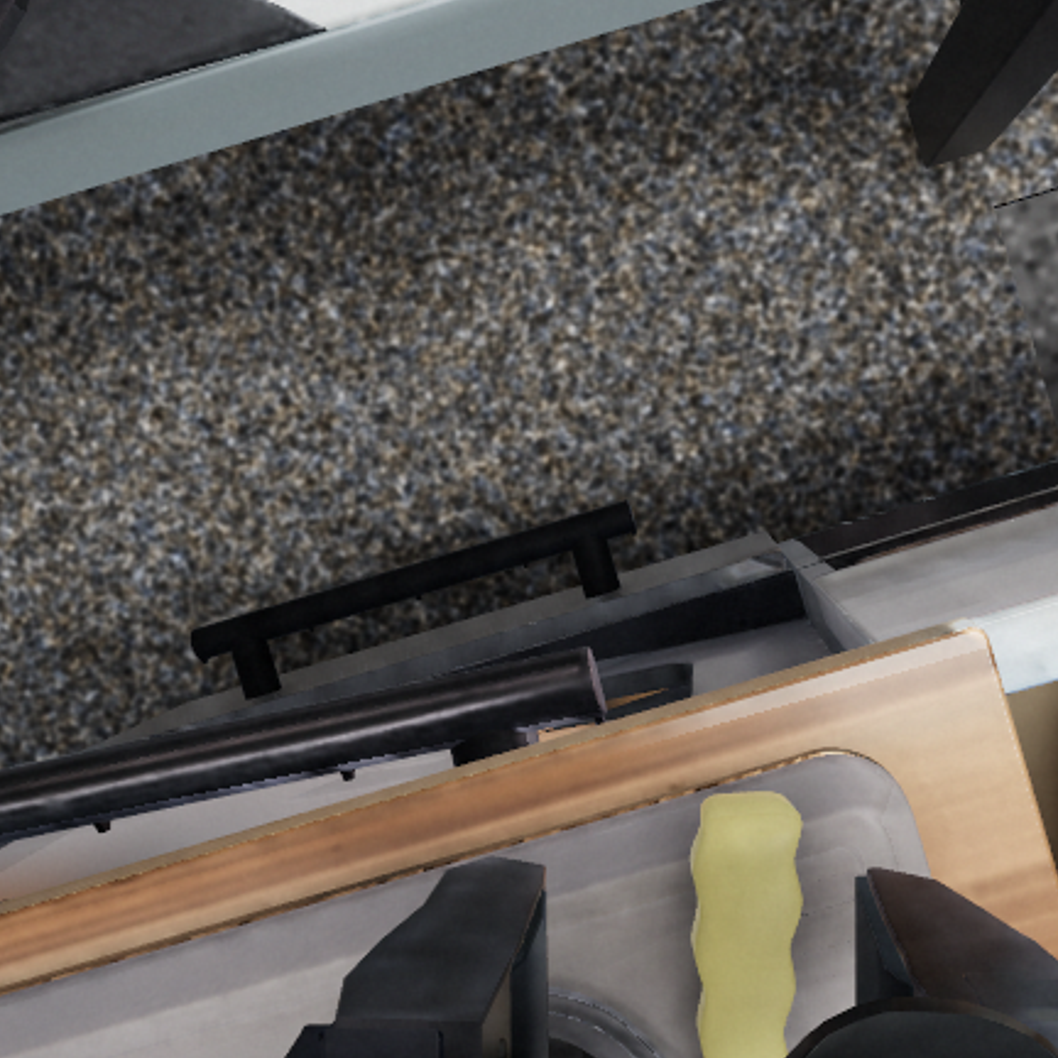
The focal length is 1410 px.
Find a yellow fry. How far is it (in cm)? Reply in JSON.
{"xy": [770, 902], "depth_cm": 19.0}
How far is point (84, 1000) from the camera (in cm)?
21.0
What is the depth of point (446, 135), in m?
0.739
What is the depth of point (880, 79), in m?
0.732
